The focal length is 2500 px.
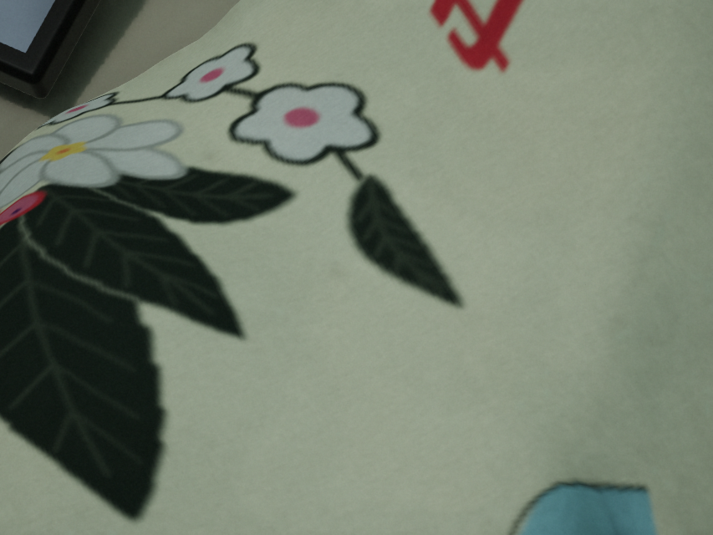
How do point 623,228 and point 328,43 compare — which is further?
point 328,43

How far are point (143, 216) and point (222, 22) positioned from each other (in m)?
0.114

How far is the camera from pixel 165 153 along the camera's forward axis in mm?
922

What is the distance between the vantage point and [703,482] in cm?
83.5

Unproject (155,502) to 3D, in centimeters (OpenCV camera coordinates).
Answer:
(-6.6, 7.7, 81.4)

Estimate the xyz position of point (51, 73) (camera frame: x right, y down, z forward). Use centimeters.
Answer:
(-12.4, -7.9, 101.6)

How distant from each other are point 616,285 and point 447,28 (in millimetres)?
140

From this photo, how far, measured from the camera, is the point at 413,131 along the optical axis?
3.003ft

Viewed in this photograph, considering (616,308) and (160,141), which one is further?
(160,141)

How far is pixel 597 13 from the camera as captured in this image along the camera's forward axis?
928 millimetres

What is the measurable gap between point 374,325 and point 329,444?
0.175ft

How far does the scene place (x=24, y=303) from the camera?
2.848 feet

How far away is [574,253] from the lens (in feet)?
2.847

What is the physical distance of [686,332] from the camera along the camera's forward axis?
86.0 cm

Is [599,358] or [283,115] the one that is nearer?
[599,358]

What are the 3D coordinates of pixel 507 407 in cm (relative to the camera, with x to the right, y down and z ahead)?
(5.0, 4.6, 82.2)

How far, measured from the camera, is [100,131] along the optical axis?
935mm

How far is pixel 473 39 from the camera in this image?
3.080ft

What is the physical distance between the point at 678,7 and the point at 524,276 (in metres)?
0.129

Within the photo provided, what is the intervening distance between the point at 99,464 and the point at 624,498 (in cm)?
17.3

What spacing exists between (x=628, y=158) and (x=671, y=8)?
6.9 cm
